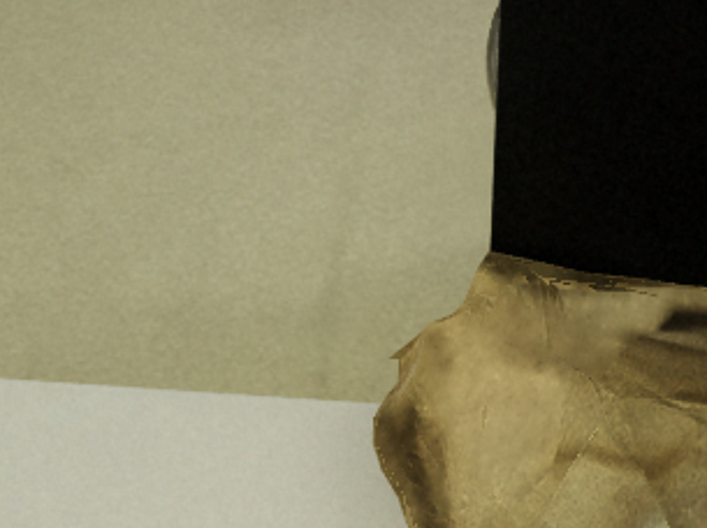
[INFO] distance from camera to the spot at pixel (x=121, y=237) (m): 2.50
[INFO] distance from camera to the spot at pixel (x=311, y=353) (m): 2.43
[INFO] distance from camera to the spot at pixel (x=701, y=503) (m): 1.18
